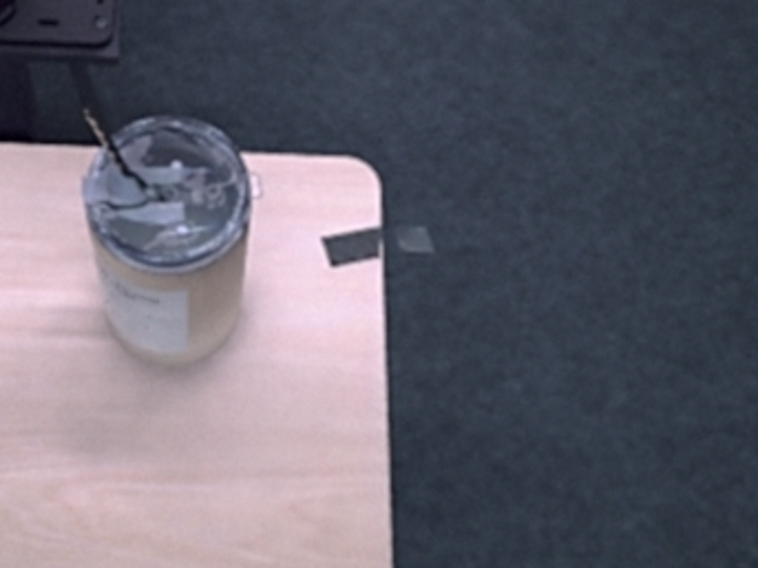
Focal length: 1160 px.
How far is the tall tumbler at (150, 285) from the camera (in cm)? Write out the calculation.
True size ≈ 8.1 cm
Edges: (99, 288), (242, 282)
Apparent size = √((242 − 99)² + (288 − 282)²) = 143 px
Depth = focal length × true size ÷ apparent size = 1160 × 8.1 ÷ 143 = 65.7 cm
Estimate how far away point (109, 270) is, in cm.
61.1
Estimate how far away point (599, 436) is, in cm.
132.3
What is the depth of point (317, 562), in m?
0.670
